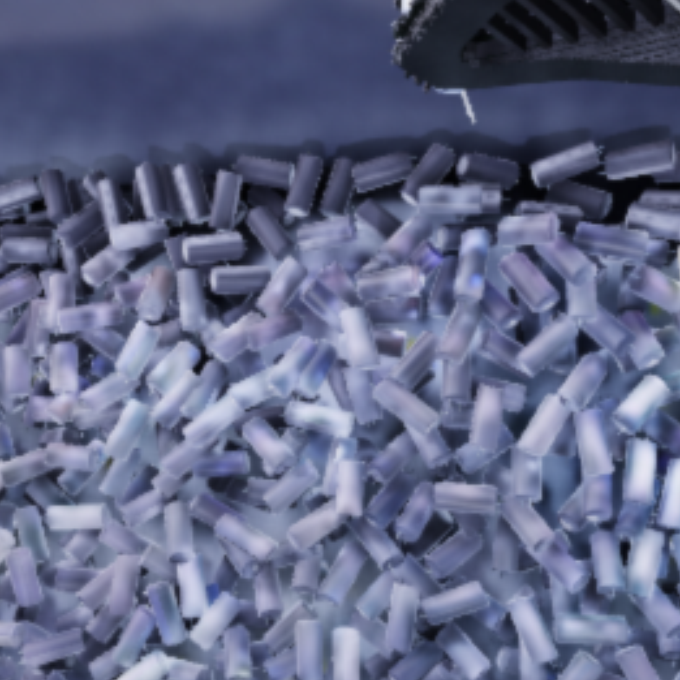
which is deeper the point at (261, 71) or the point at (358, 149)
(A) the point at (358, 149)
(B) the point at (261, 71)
A
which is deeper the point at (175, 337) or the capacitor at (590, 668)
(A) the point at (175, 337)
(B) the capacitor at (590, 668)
A
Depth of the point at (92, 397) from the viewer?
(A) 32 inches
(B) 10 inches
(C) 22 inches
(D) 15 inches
D
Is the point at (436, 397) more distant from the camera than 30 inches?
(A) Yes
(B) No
B
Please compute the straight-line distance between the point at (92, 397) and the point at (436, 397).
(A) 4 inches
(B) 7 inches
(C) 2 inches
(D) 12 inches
B
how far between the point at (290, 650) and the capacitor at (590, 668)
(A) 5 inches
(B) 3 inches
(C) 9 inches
A
